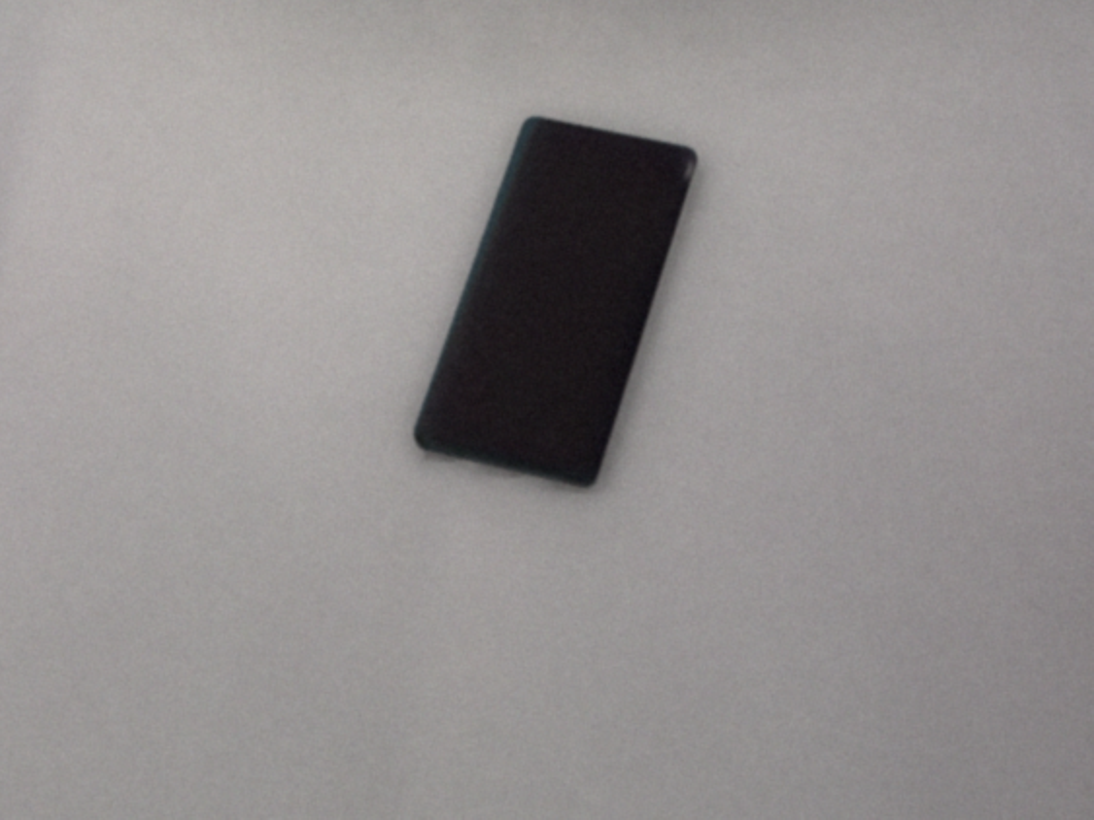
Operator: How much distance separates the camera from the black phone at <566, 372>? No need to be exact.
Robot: Relative to the camera, the black phone at <566, 372> sits at a depth of 95 cm.
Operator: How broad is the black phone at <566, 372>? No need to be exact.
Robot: The breadth of the black phone at <566, 372> is about 7 cm.
